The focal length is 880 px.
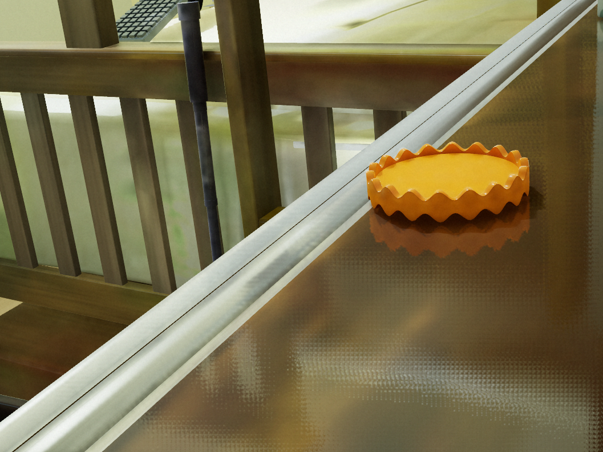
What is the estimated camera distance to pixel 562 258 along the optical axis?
0.474 ft

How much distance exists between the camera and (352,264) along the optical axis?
0.152 m

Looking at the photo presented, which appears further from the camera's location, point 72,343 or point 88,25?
point 72,343

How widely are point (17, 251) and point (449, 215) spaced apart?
1.436m

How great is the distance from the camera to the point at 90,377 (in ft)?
0.431

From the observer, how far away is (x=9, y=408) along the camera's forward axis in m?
0.667

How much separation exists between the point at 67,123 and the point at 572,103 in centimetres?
122.7

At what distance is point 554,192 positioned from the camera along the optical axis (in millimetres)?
173

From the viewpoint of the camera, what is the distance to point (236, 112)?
1.045 metres

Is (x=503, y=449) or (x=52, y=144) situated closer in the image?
(x=503, y=449)

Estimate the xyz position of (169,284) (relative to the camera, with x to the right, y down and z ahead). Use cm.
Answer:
(-20.2, 8.9, 134.3)

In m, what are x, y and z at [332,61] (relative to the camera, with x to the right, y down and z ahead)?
(0.037, -0.195, 1.040)

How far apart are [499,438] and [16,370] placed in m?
1.651

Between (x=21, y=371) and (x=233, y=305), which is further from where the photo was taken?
(x=21, y=371)

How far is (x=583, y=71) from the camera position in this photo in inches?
10.42

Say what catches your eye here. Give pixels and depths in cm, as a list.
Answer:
- dark grey pole [196, 78]: 111.8 cm
- scalloped disc [422, 187]: 17.1 cm

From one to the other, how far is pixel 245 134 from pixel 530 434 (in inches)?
37.92

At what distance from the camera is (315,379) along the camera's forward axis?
0.386ft
